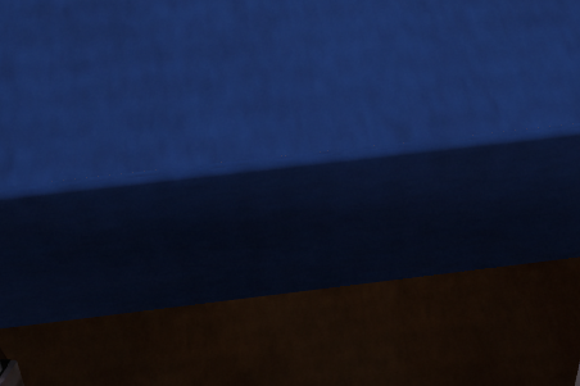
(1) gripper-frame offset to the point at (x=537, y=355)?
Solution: right: 55 mm; down: 49 mm; forward: 58 mm
